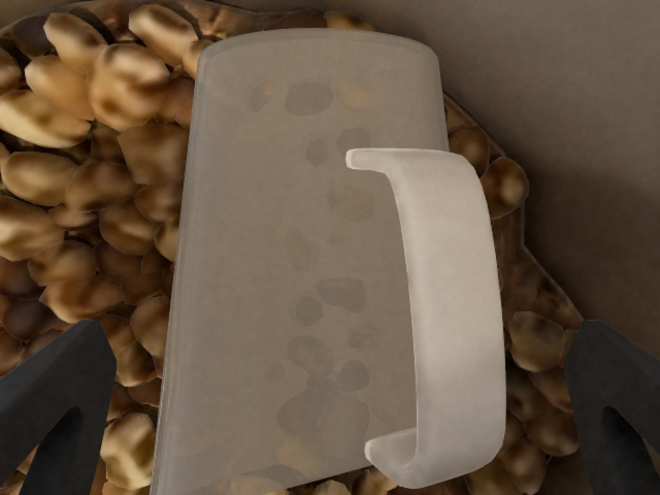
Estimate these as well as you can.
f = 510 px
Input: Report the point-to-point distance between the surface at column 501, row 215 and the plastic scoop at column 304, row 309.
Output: 7.3 cm
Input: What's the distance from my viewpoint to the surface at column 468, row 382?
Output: 6.9 cm
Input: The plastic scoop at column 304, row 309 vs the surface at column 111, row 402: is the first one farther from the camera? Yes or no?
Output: no
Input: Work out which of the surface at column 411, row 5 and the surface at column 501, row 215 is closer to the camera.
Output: the surface at column 411, row 5
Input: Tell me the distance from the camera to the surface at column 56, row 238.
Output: 14.0 cm
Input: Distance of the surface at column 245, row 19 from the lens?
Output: 13.2 cm
